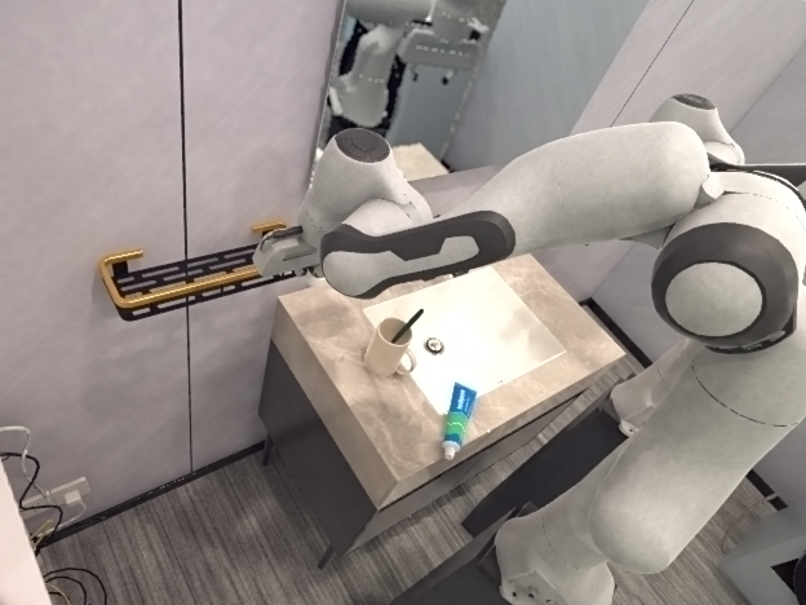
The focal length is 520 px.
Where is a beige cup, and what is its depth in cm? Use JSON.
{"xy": [382, 349], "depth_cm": 106.2}
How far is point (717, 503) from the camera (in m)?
0.576
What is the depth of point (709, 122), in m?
0.856
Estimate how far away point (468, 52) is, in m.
0.916
